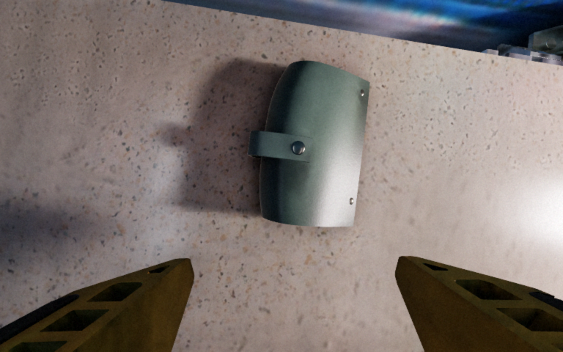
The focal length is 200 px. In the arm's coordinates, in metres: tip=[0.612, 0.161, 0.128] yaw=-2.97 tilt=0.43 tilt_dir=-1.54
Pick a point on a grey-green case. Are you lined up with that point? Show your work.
Grey-green case: at (328, 143)
Going straight down, the gripper lands at: (286, 237)
Offset right in the image ≈ 0.028 m
Offset up in the image ≈ 0.062 m
Image right, in the arm's axes = (cos(yaw), sin(yaw)) = (cos(-2.97), sin(-2.97)) = (-0.985, -0.171)
Image up, in the arm's axes = (-sin(yaw), cos(yaw)) = (0.171, -0.985)
Move = offset right · image right + offset up · image up = 0.028 · (-0.985, -0.171) + 0.062 · (0.171, -0.985) = (-0.017, -0.066) m
New position = tip + move = (0.612, 0.161) + (-0.017, -0.066) = (0.595, 0.095) m
Length of the move = √((-0.017)² + (-0.066)²) = 0.068 m
Lined up (within 0.02 m)? 0.068 ≥ 0.02, so no
